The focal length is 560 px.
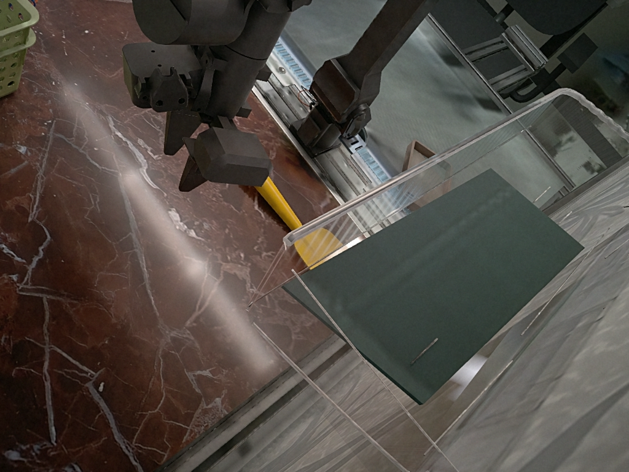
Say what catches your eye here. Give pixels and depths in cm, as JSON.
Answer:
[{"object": "green basket", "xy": [10, 85], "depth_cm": 62.9}, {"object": "dark green rectangular slab", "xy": [473, 252], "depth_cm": 37.8}]

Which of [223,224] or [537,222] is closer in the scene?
[537,222]

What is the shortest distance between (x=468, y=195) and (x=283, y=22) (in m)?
0.205

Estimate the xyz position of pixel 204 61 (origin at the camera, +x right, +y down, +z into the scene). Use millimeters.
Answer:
(-90, -143, 463)

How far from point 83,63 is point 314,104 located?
1.060ft

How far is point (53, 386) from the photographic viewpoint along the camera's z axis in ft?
1.702

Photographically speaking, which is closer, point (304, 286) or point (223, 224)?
point (304, 286)

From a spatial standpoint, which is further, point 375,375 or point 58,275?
point 58,275

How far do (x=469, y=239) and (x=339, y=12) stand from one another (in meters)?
0.813

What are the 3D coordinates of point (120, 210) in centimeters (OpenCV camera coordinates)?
(-22.1, -2.9, 64.2)

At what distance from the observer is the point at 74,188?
24.68 inches

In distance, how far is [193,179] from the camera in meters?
0.537

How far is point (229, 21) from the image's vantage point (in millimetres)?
408

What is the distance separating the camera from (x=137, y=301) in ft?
1.963

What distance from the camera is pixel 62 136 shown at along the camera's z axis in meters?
0.652

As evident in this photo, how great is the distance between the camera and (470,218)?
0.397 meters

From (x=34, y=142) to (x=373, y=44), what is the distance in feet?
1.354

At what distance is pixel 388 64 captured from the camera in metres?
1.065
